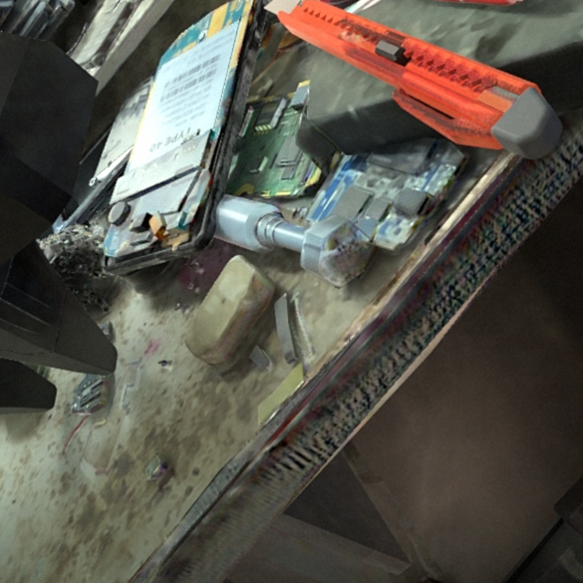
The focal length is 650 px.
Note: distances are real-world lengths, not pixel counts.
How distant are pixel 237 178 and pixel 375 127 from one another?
0.244 ft

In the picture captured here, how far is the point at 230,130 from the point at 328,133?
4.9 centimetres

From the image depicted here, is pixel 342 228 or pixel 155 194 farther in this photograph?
pixel 155 194

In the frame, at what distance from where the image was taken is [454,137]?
5.81 inches

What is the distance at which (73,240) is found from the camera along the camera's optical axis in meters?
0.28

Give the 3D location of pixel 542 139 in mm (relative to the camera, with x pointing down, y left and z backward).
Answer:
(-30, -49, -129)

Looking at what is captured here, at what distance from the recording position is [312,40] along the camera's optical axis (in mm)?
211

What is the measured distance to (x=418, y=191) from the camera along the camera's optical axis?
0.599 ft

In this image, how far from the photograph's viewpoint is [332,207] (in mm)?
207

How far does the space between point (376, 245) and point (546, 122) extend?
2.64 inches

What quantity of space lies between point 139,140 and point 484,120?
179 mm

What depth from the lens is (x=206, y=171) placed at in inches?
9.14

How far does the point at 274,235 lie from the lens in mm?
206

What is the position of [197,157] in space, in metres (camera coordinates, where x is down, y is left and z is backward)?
(-0.049, 0.034, -0.234)

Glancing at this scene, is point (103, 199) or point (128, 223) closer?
point (128, 223)

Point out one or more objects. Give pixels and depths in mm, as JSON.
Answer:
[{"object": "phone component", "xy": [180, 170], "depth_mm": 239}, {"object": "red utility knife", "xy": [472, 100], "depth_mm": 144}, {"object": "small blue circuit board", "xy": [376, 184], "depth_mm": 198}]

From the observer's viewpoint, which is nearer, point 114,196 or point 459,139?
point 459,139

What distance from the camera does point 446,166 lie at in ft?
0.59
